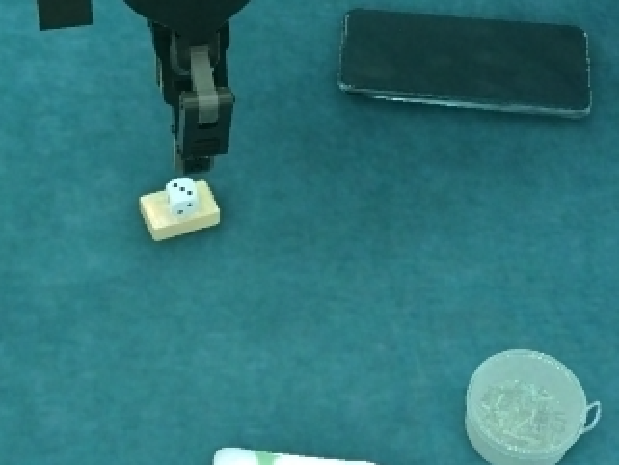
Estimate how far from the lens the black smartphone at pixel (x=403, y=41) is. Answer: Its depth is about 1.008 meters.
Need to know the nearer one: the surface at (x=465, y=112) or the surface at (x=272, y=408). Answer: the surface at (x=272, y=408)
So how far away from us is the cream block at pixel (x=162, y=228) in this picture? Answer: It's roughly 0.905 meters from the lens.
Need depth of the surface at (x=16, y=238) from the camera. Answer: 0.908 meters or so.
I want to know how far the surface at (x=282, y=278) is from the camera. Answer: The surface at (x=282, y=278) sits about 0.906 meters away.
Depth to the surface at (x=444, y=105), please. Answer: The camera is 0.991 meters from the surface at (x=444, y=105).
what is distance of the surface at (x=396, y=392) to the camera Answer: 0.869 meters from the camera.
